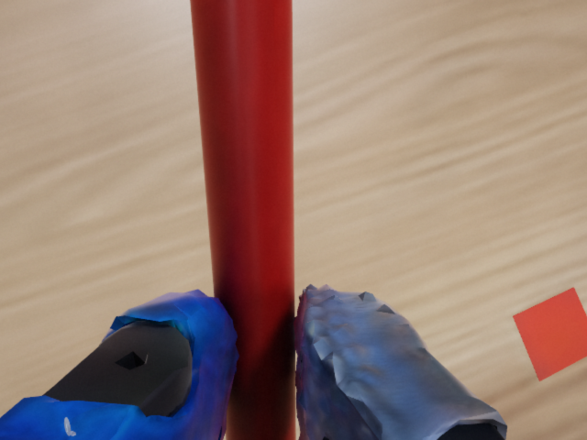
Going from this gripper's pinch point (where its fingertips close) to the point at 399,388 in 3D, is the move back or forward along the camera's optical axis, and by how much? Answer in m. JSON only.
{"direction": "back", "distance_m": 0.027}

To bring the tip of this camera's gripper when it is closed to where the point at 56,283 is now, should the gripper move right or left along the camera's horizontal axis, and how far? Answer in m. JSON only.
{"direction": "left", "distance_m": 0.054}

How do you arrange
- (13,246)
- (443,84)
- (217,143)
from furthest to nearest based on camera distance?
(443,84)
(13,246)
(217,143)

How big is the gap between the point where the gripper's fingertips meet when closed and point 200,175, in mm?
124

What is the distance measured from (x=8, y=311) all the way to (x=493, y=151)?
5.21 inches

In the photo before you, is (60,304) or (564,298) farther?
(564,298)

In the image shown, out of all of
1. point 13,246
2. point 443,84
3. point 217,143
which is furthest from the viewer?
point 443,84

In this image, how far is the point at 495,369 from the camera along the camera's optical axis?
226 millimetres

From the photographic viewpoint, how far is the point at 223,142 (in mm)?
68

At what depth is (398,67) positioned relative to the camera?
0.718 feet

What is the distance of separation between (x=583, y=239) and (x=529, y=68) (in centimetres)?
5.0

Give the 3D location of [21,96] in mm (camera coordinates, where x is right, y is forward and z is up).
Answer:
(-65, 200, 30)

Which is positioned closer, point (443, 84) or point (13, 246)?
point (13, 246)

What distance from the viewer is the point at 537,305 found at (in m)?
0.228

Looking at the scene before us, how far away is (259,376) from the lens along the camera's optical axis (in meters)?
0.083

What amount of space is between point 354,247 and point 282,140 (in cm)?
14.9

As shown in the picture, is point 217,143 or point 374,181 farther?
point 374,181

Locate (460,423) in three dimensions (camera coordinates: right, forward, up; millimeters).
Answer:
(12, 57, -14)

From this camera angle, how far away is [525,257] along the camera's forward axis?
227mm

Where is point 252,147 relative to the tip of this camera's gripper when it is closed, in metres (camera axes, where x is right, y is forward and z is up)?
(0.000, -0.020, 0.013)

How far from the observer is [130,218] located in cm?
20.5

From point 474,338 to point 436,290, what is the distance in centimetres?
1.8

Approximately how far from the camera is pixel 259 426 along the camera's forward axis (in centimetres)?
8.7

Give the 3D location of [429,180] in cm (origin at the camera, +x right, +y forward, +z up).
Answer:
(3.7, 22.1, 1.1)

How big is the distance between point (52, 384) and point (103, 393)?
0.151 m

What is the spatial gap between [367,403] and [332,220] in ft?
0.517

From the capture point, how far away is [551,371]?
22.9cm
